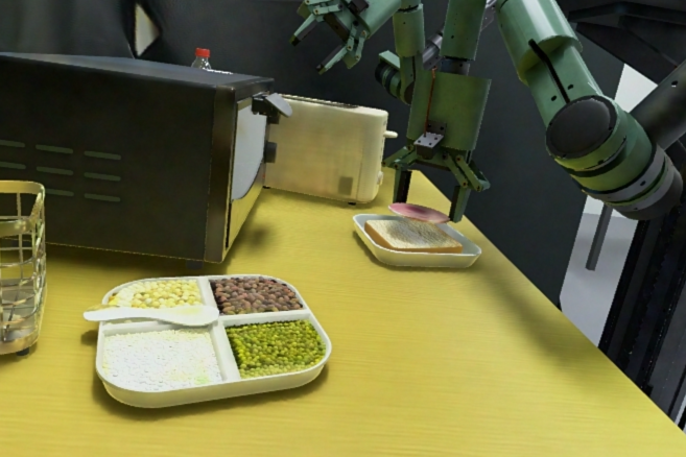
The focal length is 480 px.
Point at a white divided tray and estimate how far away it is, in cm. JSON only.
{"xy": [166, 395], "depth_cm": 30.5}
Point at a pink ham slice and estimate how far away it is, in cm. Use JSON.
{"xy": [438, 218], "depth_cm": 64.8}
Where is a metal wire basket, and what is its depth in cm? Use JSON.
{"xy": [19, 312], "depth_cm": 37.9}
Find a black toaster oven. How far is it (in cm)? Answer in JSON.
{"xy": [163, 147], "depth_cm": 45.8}
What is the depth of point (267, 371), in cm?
33.9
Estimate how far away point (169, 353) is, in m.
0.341
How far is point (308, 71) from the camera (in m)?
1.347
